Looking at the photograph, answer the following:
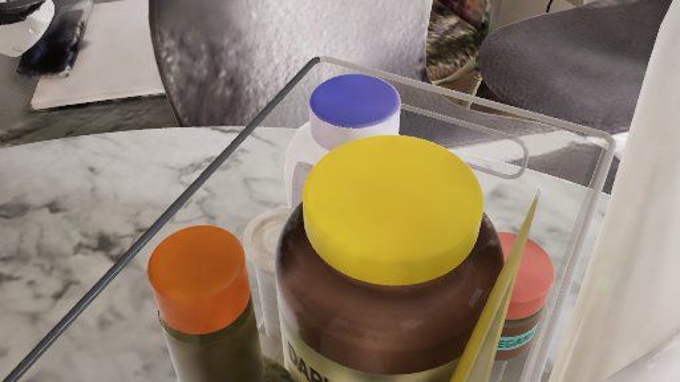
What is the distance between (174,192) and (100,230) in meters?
0.053

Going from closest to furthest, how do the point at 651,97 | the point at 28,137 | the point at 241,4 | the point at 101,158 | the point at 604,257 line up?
the point at 651,97
the point at 604,257
the point at 101,158
the point at 241,4
the point at 28,137

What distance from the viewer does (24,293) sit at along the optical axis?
0.385 metres

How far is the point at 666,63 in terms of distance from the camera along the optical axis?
186mm

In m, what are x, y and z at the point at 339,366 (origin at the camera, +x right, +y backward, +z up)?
(0.000, -0.213, -0.056)

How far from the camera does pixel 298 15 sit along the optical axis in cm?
81.9

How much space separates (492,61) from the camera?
3.425ft

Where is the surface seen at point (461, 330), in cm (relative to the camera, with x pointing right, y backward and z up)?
(3.7, -20.4, -4.3)

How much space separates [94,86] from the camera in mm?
997

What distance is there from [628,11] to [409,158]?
1.095m

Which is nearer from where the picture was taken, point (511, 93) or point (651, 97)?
point (651, 97)

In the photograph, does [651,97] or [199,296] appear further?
[651,97]

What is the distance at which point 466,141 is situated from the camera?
0.929 metres

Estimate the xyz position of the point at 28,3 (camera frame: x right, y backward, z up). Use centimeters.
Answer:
(-17.0, -36.4, 10.3)

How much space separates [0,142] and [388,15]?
563 mm

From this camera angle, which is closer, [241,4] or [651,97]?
[651,97]

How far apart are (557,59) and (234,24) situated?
0.549 metres

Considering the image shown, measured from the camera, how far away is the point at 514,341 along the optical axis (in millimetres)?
329

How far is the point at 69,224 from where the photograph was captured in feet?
1.391

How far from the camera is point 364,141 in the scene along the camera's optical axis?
0.224 meters

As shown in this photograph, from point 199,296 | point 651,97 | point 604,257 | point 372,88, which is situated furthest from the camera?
point 372,88

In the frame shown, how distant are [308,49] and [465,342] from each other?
688mm

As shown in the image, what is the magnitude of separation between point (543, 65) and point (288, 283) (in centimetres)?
91.2
